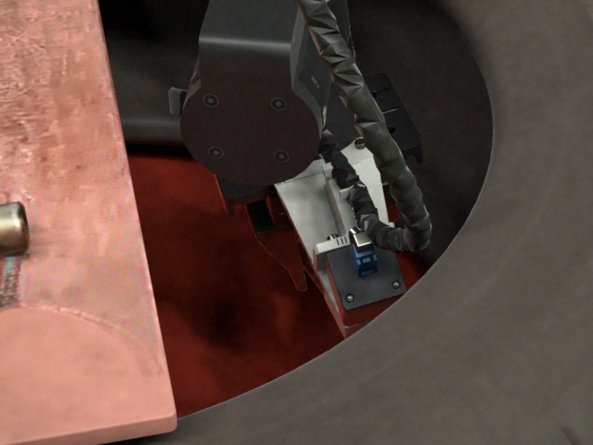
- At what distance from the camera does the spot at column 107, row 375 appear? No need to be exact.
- I'd estimate 40cm.
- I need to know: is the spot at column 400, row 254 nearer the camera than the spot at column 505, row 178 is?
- no
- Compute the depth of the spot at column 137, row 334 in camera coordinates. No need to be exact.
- Around 41cm.
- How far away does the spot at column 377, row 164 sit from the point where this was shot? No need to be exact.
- It's 44cm away.
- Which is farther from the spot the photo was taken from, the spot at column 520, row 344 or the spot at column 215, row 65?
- My answer is the spot at column 215, row 65.
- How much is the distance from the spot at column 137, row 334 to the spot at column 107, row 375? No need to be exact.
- ~2cm
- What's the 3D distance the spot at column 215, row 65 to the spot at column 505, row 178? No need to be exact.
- About 12cm, straight-line.
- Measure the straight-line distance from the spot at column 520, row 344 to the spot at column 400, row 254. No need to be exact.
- It comes to 36cm.
